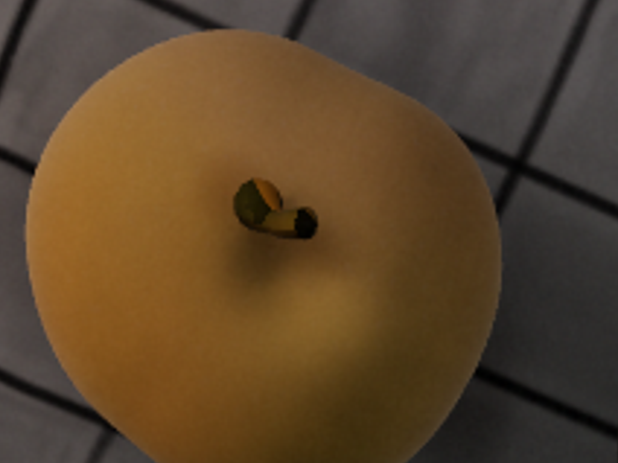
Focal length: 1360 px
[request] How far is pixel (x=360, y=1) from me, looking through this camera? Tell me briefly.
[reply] Maybe 0.26 meters.
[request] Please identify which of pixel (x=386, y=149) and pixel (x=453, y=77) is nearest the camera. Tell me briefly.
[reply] Pixel (x=386, y=149), it seems.
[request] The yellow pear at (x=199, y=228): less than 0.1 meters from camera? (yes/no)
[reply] No
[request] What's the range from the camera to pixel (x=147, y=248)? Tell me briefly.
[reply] That's 0.19 meters.
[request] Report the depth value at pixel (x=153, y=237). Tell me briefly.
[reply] Close to 0.19 meters.
